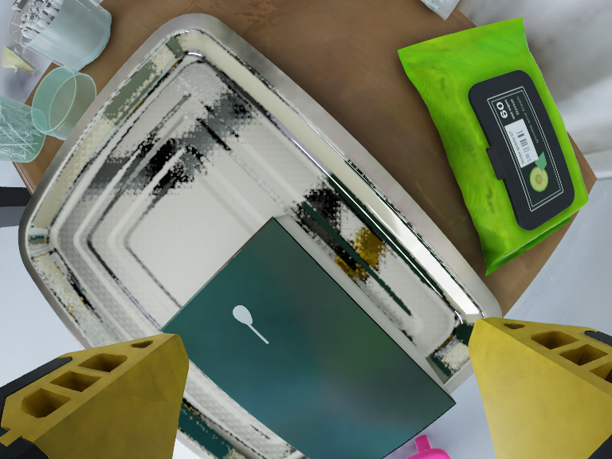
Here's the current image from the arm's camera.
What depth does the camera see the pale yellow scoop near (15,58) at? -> 0.675 m
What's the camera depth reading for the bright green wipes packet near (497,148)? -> 0.171 m
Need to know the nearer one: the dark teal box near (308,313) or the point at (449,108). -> the dark teal box near (308,313)
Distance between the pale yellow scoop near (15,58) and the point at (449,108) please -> 1.354 m
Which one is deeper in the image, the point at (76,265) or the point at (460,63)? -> the point at (76,265)
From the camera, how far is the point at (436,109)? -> 0.192 m
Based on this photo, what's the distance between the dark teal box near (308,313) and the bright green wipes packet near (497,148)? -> 0.152 m
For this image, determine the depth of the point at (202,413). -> 0.230 m
